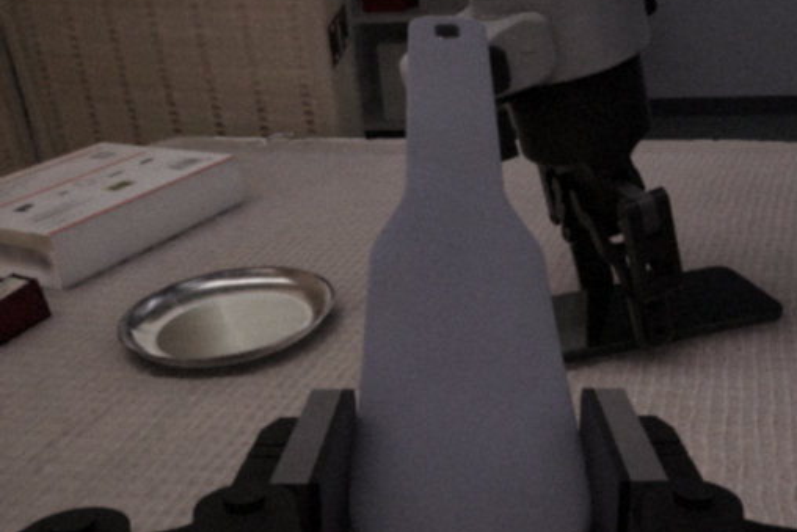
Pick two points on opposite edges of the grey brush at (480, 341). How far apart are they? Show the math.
Actual size ≈ 3.8 cm
Edge pixels: (362, 341), (560, 341)
Apparent size = 560 − 362 = 198 px
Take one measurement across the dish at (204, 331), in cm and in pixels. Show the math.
Actual size ≈ 13.6 cm
Edge pixels: (119, 338), (335, 295)
Apparent size = √((335 − 119)² + (338 − 295)²) = 220 px
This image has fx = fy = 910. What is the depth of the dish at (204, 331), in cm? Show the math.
Depth = focal length × actual size / apparent size = 910 × 13.6 / 220 = 56.3 cm
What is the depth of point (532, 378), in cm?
16.7
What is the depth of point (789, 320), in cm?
56.1
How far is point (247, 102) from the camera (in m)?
1.133
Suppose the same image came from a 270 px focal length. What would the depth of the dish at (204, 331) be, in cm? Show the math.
Depth = focal length × actual size / apparent size = 270 × 13.6 / 220 = 16.7 cm
